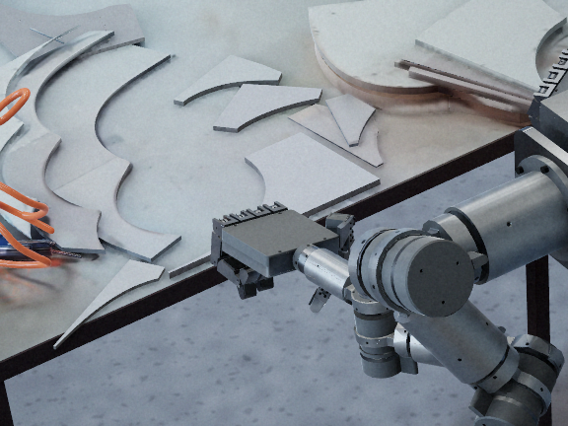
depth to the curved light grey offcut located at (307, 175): 3.53 m.
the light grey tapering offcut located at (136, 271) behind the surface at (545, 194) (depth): 0.79 m.
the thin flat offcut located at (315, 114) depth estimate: 3.69 m.
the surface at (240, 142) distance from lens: 3.65 m.
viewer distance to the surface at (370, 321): 2.82 m.
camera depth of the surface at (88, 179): 3.58 m.
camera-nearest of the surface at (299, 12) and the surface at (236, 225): The surface at (236, 225).
